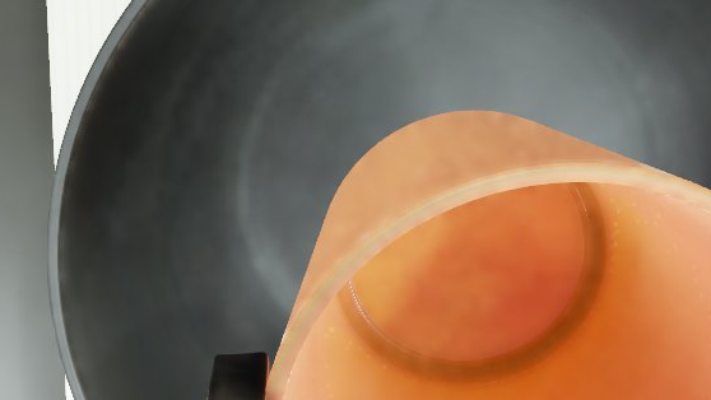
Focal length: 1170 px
distance from camera to point x=78, y=221 ... 23.1cm.
point x=663, y=237 depth from viewpoint ... 19.5cm.
nearest pick (point x=172, y=3, point x=279, y=92) ... Point x=172, y=3.
point x=279, y=92 / point x=358, y=47 distance ... 2.1cm.
